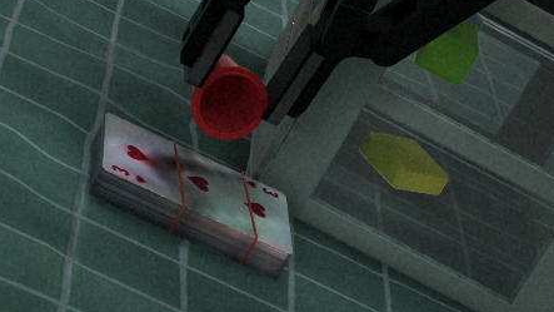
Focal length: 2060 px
- Using depth, how far is the surface at x=84, y=138 from the small red cup seen at x=223, y=112?
1. 0.10 m
2. 0.04 m
3. 0.06 m
- 3.
- Guess how far the small red cup seen at x=223, y=112 is from the lens.
1. 0.44 m
2. 0.82 m
- 2.
- What's farther from the viewpoint: the surface at x=285, y=99 or the surface at x=138, y=75?
1. the surface at x=138, y=75
2. the surface at x=285, y=99
- 1.
- Depth of the surface at x=84, y=138 from the viewer?
1. 0.18 m
2. 0.30 m
3. 0.50 m
4. 0.85 m
- 4.
- What's the camera's distance to the surface at x=40, y=25?
1. 0.12 m
2. 0.92 m
3. 0.47 m
4. 0.24 m
- 2.
- What's the camera depth reading for the surface at x=304, y=115?
1. 0.44 m
2. 0.87 m
3. 1.72 m
- 2.
- Any idea how far the surface at x=40, y=25 is from the surface at x=285, y=99?
1. 0.66 m
2. 0.17 m
3. 1.30 m
4. 0.33 m
- 2.
- Guess how far the surface at x=246, y=83 is from the lens.
1. 0.82 m
2. 0.58 m
- 1.
